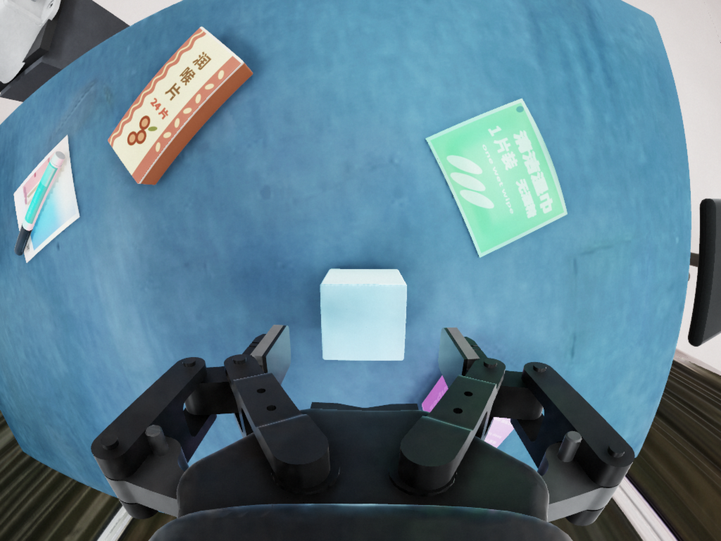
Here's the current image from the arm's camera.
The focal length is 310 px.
i need the depth for the light blue cube @ column 356, row 329
1) 29.5cm
2) 47.9cm
3) 77.6cm
4) 18.2cm
-> 4)
Could you tell me how far apart the green flat packet @ column 484, row 161 and the teal marker @ column 36, row 208 really are?
1) 43.8cm
2) 92.2cm
3) 407.7cm
4) 193.9cm
-> 1)
Quick one: depth of the teal marker @ column 36, row 208?
1) 106.1cm
2) 35.0cm
3) 61.0cm
4) 20.1cm
-> 4)
Give me the range from the camera to the green flat packet @ column 484, row 161.
1) 11.8cm
2) 20.3cm
-> 2)
Please report the distance between the lens and the point at column 219, row 457.
1) 3.5cm
2) 5.8cm
-> 2)
So how far away from us is the point at column 467, row 166 in this picture?
1) 20.4cm
2) 11.5cm
-> 1)
